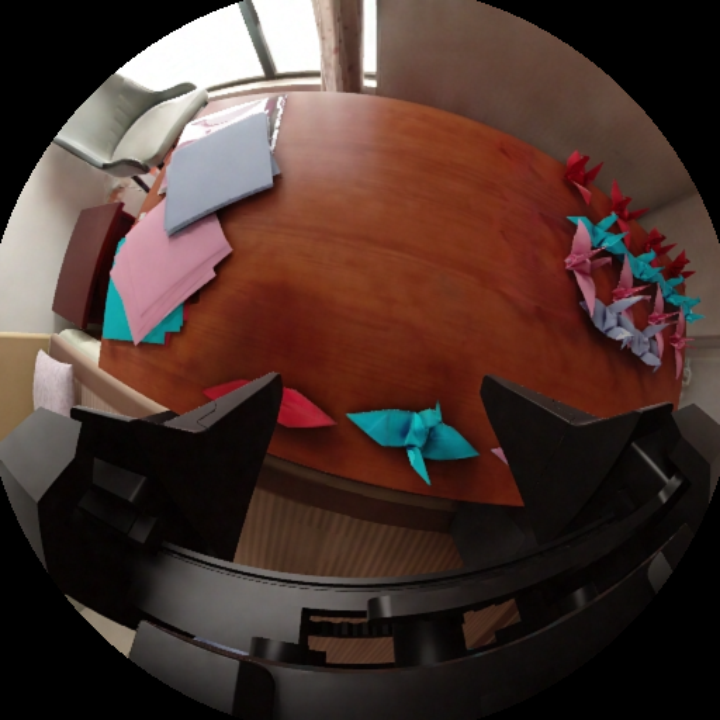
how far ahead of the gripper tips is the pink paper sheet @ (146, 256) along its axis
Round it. 7 inches ahead.
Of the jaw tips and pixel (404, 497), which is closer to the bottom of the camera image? Pixel (404, 497) is closer to the bottom edge than the jaw tips.
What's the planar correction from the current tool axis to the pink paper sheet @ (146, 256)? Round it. It's 11 inches to the left and 3 inches up in the gripper's frame.
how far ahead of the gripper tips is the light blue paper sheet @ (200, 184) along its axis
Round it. 8 inches ahead.
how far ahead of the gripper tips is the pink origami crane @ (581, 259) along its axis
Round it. 5 inches ahead.
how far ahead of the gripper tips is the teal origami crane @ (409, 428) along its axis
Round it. 3 inches ahead.
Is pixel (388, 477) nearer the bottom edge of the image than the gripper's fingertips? Yes.
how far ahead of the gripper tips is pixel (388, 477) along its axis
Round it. 3 inches ahead.
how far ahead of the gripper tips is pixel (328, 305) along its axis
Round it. 6 inches ahead.
